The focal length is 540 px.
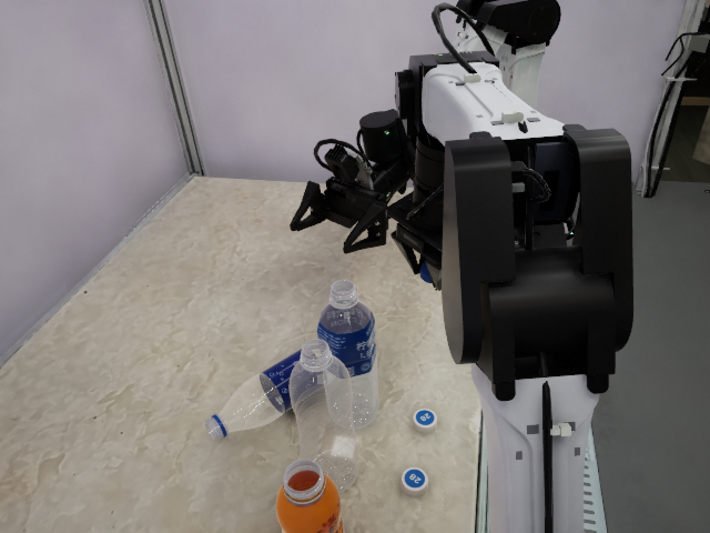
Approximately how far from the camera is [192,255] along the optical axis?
1013mm

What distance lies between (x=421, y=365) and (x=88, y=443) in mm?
444

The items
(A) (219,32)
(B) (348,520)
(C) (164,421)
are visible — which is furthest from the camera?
(A) (219,32)

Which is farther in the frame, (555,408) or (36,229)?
(36,229)

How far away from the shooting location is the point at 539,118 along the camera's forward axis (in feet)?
1.019

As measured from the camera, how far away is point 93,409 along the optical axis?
72.4cm

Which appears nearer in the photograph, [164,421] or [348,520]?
[348,520]

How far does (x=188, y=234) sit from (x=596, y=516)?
0.845m

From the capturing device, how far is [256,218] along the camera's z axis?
43.86 inches

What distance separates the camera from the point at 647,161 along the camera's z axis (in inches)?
43.39

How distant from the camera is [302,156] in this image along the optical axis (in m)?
1.290

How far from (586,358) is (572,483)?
7.6 cm

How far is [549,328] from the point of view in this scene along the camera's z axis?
281 millimetres

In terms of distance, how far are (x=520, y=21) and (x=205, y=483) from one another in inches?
28.98

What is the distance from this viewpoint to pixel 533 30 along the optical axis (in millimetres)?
774

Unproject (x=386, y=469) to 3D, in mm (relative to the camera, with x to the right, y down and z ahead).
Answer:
(37, 236, 625)

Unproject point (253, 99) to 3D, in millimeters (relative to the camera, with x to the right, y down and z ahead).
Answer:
(-233, -383, 1233)
